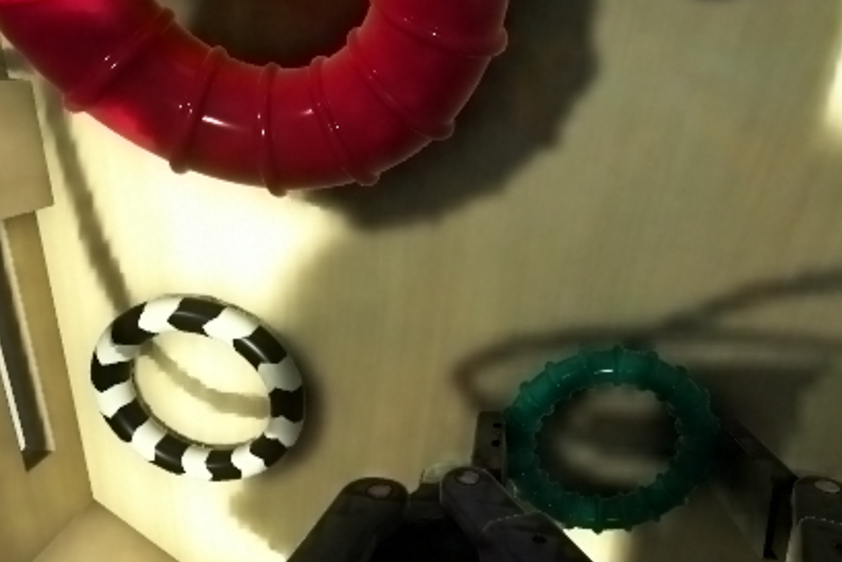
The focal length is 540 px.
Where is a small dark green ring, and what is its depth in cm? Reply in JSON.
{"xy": [659, 379], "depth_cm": 14.5}
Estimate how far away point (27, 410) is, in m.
0.155
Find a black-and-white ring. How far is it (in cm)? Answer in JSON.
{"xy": [116, 368], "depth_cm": 15.1}
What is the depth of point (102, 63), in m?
0.094
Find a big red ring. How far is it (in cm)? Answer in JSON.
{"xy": [417, 29], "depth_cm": 9.4}
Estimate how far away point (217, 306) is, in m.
0.146
